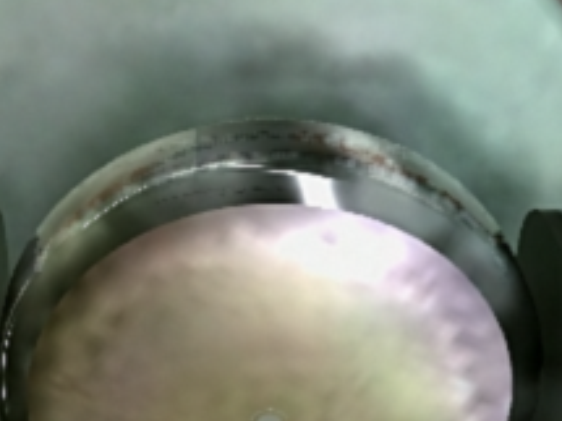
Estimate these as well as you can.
For this image, is the camera closer to the point at (111, 126) or not, when compared with the point at (320, 288)?
No
For this image, is the camera closer to the point at (393, 194) or not, when compared with the point at (24, 79)?
Yes
Quick one: depth of the point at (132, 309)? A rough figure will do.
3 in from the camera.
Estimate the real-world distance between the point at (132, 309) and the point at (487, 268). A rough figure will do.
Straight line: 1 in.
What's the camera's distance to the point at (35, 370)? A rough figure will do.
Estimated at 3 in.
Please report the distance between the lens and the point at (487, 268). A rough figure will do.
The camera is 3 in from the point at (487, 268).
